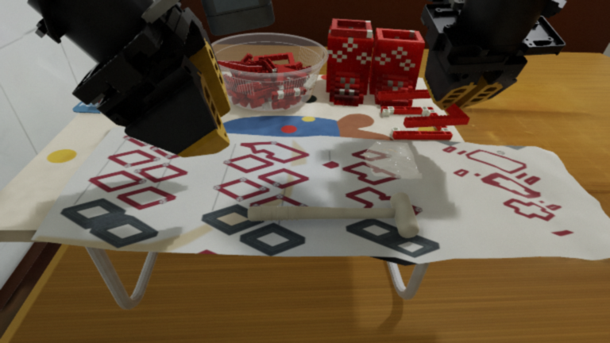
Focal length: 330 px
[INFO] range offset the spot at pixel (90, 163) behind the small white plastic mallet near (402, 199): 51 millimeters
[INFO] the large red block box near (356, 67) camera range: 481 millimeters
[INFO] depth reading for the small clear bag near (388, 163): 366 millimeters
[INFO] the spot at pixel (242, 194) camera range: 321 millimeters
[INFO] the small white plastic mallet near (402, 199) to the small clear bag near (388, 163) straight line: 77 millimeters
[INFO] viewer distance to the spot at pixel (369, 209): 294 millimeters
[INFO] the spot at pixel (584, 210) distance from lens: 328 millimeters
